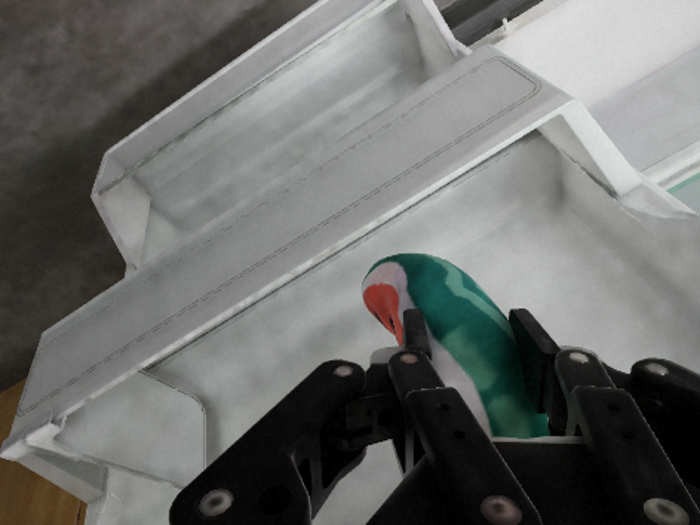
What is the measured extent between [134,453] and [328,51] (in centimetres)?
48.7

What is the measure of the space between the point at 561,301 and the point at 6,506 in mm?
869

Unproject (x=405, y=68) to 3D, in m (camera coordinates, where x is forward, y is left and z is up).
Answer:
(0.597, -0.078, 0.266)

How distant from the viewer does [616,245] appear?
0.310 m

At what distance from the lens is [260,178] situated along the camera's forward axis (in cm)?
64.4

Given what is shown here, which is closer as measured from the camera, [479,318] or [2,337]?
[479,318]

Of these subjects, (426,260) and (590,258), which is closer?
(426,260)

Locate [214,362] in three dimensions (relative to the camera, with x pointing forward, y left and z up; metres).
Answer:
(0.402, 0.120, -0.089)

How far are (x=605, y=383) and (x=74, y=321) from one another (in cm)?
34.3

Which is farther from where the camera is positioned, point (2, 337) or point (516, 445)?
point (2, 337)

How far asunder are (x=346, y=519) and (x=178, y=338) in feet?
0.569

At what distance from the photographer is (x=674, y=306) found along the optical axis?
0.886ft

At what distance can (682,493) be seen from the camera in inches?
2.67

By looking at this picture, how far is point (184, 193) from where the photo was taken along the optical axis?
0.646m

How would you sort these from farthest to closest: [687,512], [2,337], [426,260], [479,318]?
[2,337] > [426,260] > [479,318] > [687,512]

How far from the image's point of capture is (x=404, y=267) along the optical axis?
191 millimetres

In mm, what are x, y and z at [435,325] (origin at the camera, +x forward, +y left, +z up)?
(156, -31, -23)

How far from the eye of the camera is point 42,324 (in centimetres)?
101.4

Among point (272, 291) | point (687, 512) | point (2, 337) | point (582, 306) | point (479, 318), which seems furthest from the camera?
point (2, 337)

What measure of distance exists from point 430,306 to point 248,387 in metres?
0.303

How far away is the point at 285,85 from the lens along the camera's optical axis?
578 millimetres

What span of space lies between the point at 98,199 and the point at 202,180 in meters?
0.146

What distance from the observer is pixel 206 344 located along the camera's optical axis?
385 millimetres
